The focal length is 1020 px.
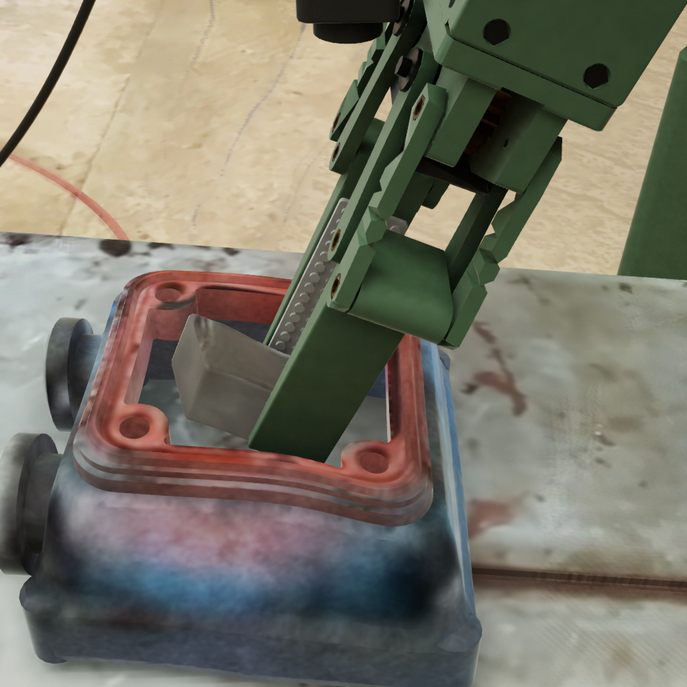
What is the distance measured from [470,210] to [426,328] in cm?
3.6

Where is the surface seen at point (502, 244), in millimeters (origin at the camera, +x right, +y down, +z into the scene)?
(36, -23, 232)

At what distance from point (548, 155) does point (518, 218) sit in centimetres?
1.6

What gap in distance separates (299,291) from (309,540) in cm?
7.9

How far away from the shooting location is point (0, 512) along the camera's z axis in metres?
0.281

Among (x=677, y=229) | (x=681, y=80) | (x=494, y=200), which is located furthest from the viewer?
(x=677, y=229)

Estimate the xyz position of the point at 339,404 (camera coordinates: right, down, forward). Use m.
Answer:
(-0.001, 0.017, 0.289)

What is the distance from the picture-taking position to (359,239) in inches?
9.15

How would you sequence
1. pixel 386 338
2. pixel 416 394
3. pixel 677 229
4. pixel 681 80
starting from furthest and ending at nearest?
pixel 677 229, pixel 681 80, pixel 416 394, pixel 386 338

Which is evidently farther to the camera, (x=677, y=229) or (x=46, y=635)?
(x=677, y=229)

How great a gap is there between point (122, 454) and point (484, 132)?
126 millimetres

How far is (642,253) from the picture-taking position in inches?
29.95

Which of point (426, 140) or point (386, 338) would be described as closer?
point (426, 140)

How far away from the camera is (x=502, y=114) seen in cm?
23.0

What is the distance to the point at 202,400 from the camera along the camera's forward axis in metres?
0.301

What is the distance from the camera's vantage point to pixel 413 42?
0.859 ft

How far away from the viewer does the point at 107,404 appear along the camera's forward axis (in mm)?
287

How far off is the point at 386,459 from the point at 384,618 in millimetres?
44

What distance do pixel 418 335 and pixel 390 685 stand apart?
0.364ft

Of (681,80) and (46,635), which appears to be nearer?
(46,635)

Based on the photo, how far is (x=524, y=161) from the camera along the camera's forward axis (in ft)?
0.720

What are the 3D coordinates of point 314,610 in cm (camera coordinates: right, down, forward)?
(-0.8, 7.4, 28.0)

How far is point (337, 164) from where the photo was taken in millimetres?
289
